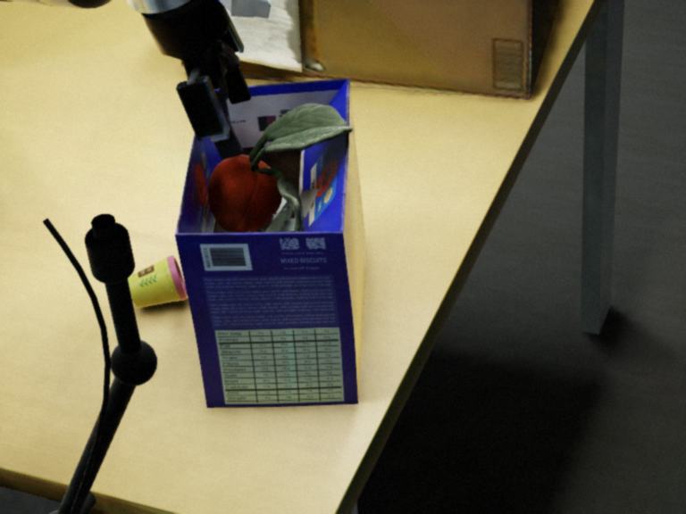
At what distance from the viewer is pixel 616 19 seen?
8.334 ft

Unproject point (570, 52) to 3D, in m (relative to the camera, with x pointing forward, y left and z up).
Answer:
(2.233, -0.297, 0.268)

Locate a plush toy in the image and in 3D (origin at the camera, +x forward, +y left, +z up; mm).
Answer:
(254,200), at (1725, 90, 57)

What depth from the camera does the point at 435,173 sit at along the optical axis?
2047 mm

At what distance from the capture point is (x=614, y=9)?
251.5 cm

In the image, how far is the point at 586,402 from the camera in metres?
2.760

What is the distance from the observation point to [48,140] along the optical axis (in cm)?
216.2

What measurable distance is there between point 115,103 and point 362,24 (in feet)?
1.118

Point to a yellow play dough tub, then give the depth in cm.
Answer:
[154,292], 187.5 cm

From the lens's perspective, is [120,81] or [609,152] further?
[609,152]

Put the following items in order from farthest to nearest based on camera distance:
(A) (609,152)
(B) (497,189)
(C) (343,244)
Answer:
(A) (609,152) > (B) (497,189) > (C) (343,244)

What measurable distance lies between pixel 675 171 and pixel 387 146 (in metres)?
1.242

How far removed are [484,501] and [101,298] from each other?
35.84 inches

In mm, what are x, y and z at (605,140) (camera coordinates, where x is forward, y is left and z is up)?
(2625, -402, 179)

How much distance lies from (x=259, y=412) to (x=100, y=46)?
75.6 centimetres

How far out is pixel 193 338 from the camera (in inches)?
73.07

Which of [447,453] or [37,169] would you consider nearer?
[37,169]

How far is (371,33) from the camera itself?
2.137 meters

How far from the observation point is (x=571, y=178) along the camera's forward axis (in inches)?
126.30
